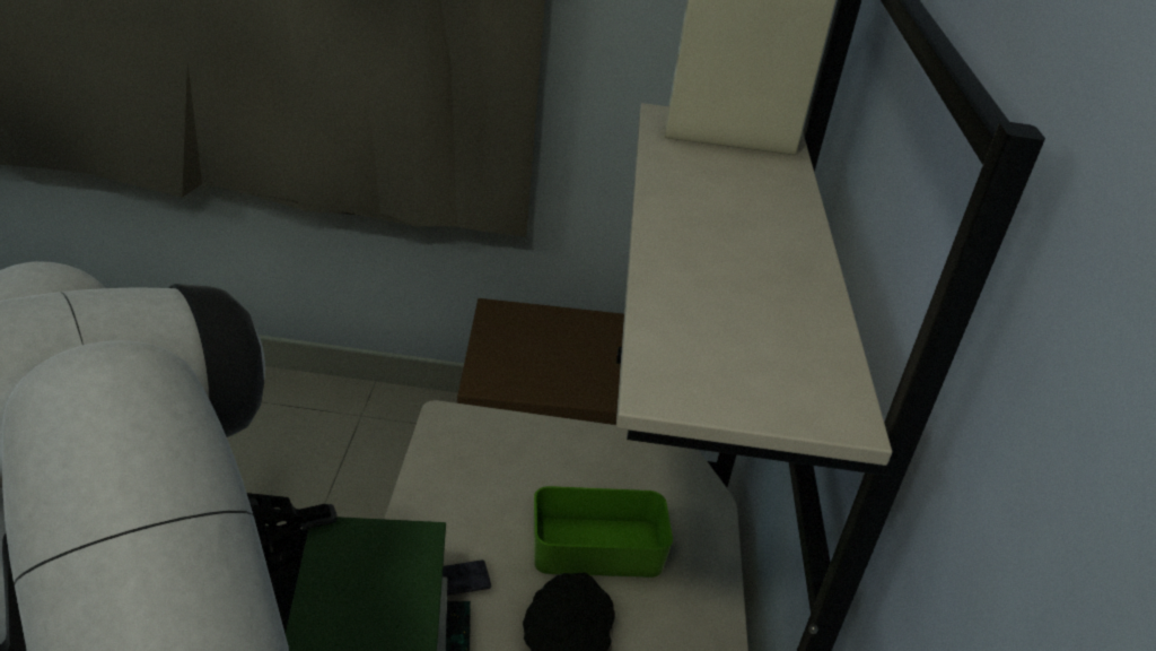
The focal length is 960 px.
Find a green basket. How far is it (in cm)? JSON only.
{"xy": [604, 520], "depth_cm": 126.3}
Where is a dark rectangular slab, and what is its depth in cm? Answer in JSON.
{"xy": [466, 579], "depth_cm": 115.2}
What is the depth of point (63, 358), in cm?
46.4
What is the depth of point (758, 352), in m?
0.736
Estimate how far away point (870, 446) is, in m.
0.658
